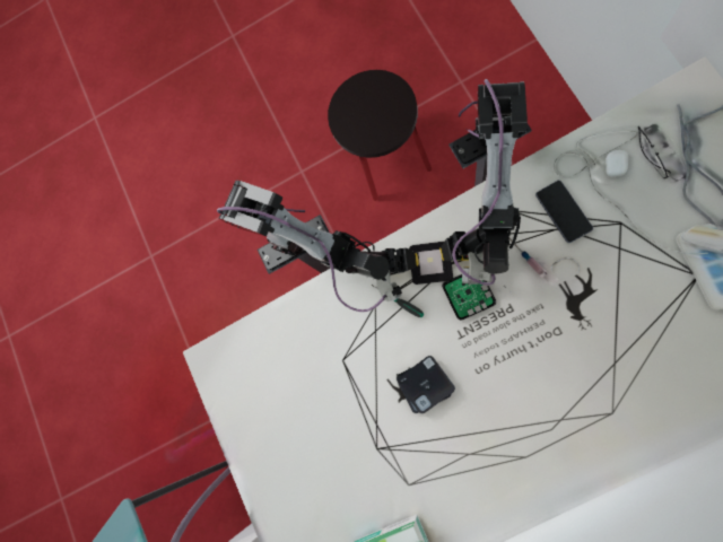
> Check: the phone at (557, 208) nearer than 0.6 m to camera? Answer yes or no.
No
> Could you tell me how far apart the phone at (557, 208) and the surface at (514, 216) really are? I need it in m.
Approximately 0.28 m.
> How far from the camera would you say the surface at (350, 140) is? I need it in m.
Approximately 1.84 m.
> Depth estimate for the surface at (514, 216), please. I need it in m.
It's roughly 1.16 m from the lens.
